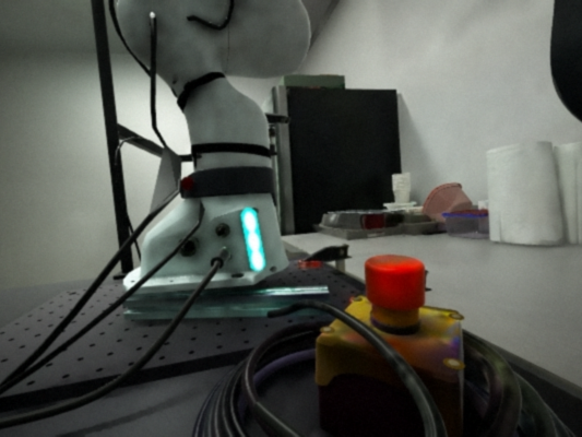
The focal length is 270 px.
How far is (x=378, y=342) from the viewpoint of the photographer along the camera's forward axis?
14.9cm

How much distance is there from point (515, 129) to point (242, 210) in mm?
1176

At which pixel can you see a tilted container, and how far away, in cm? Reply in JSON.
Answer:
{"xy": [453, 200], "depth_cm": 109.2}

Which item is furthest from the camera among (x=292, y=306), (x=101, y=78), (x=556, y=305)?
(x=101, y=78)

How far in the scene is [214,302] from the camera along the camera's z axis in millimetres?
313

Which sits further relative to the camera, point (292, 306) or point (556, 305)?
point (556, 305)

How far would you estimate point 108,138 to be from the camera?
549 millimetres

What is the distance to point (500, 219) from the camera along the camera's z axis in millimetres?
858

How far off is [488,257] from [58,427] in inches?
33.79

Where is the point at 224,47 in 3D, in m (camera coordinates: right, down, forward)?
(-0.086, -0.217, 0.339)

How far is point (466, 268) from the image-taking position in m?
0.64

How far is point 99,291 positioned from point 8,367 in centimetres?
22.3

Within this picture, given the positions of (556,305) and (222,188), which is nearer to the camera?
(222,188)

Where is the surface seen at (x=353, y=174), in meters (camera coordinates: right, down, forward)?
(0.343, -0.249, 1.559)

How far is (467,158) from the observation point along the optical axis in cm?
124.2

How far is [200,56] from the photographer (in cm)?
31.3

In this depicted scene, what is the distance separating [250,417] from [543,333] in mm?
369

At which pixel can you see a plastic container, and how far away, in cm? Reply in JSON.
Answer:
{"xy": [462, 224], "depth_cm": 100.4}

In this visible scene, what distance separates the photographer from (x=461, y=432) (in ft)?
0.42

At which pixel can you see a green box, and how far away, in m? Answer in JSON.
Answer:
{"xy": [308, 81], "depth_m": 1.632}
